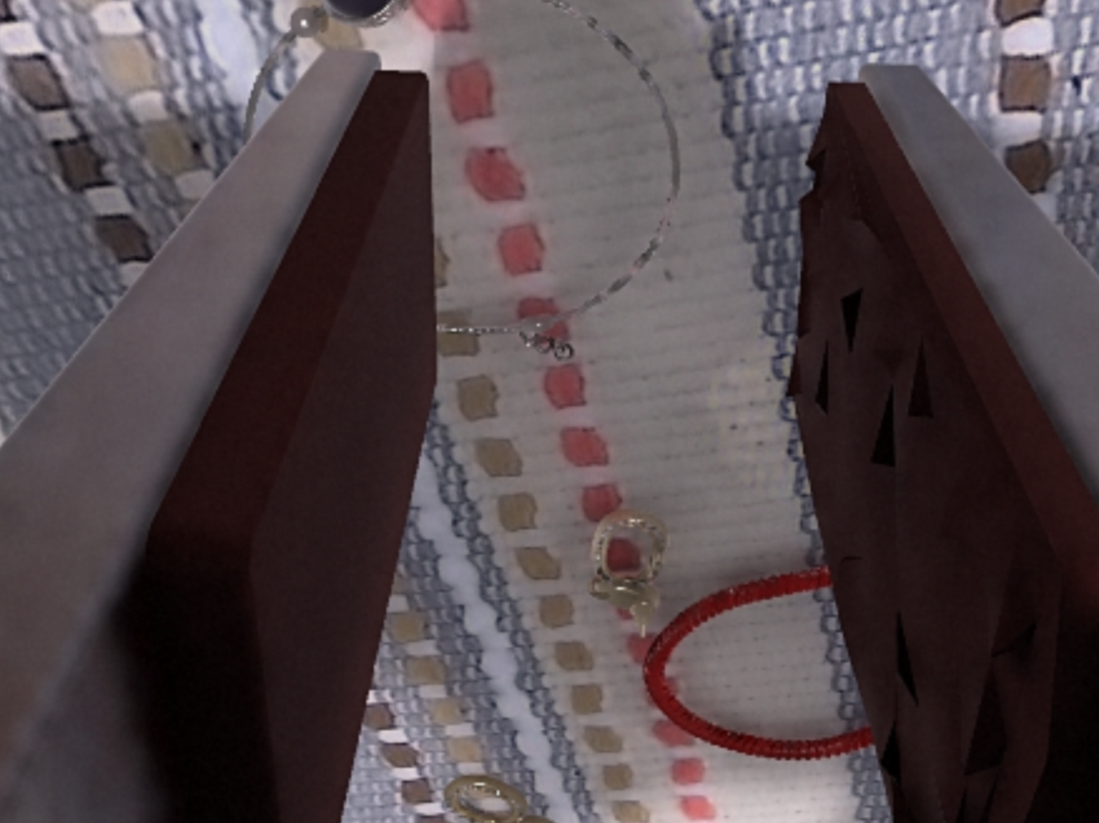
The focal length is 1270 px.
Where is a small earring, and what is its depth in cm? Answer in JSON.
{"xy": [636, 585], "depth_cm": 21.7}
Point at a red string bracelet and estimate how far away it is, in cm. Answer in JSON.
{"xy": [666, 643], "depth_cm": 22.4}
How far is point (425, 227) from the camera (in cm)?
7.4
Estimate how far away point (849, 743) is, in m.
0.24
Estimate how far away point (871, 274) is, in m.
0.06
